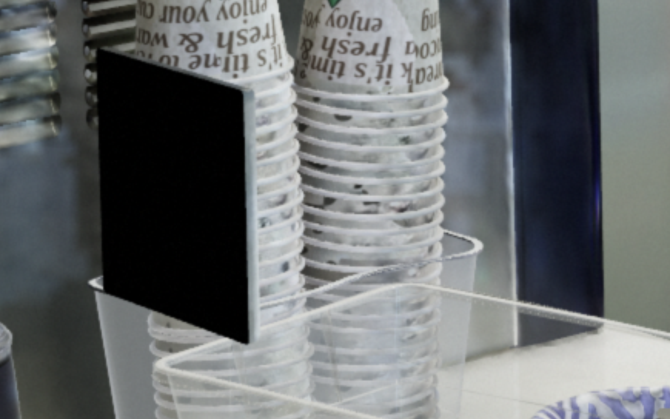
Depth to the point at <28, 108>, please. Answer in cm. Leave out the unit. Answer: 245
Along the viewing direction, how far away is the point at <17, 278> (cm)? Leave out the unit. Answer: 246
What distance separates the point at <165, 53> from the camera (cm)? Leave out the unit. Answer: 240
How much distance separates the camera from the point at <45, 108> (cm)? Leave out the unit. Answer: 246
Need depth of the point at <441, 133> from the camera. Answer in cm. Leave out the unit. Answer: 251
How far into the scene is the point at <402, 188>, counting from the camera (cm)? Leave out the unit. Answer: 249
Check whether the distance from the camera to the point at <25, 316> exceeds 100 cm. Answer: Yes
